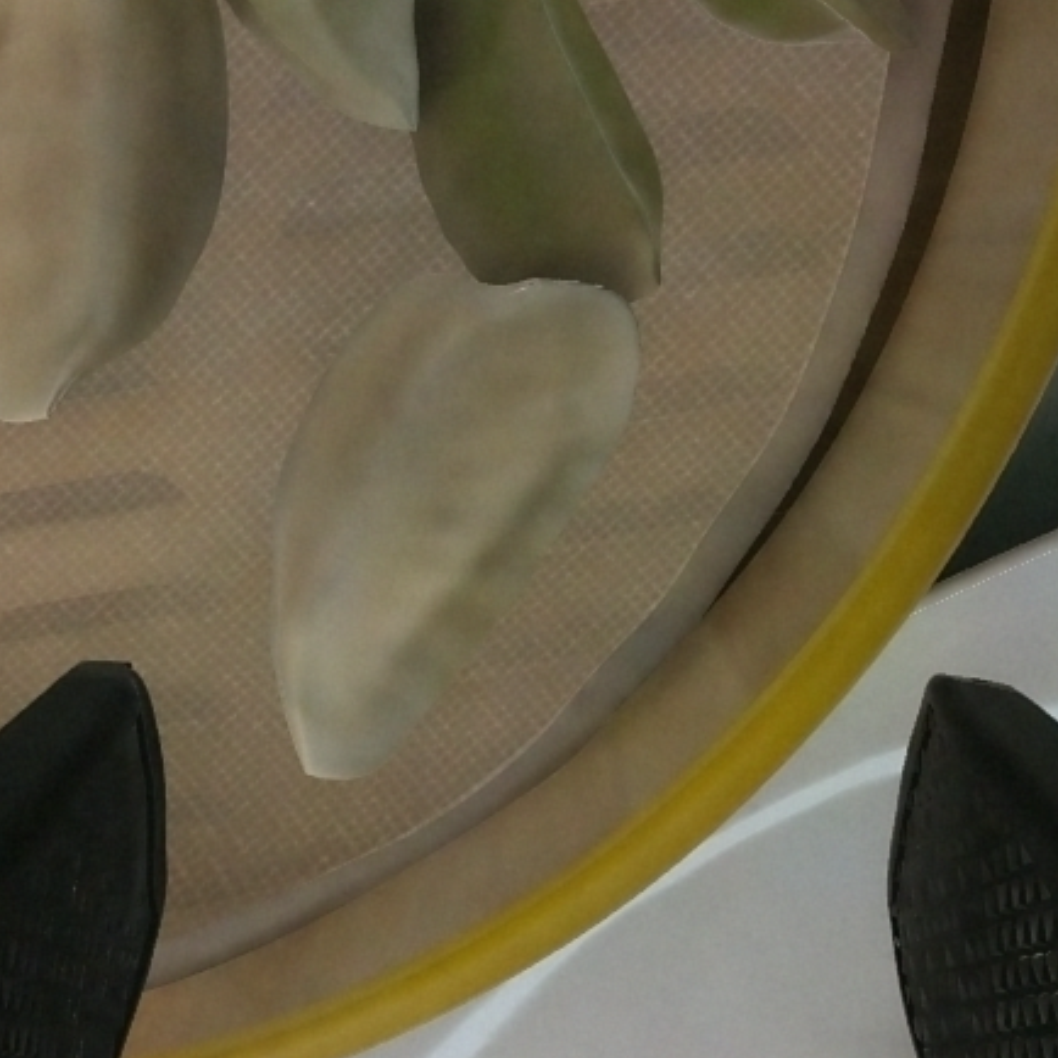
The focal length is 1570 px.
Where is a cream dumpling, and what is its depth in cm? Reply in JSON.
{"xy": [496, 401], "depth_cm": 15.7}
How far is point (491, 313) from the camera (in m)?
0.147
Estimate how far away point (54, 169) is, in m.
0.159
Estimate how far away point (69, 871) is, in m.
0.098
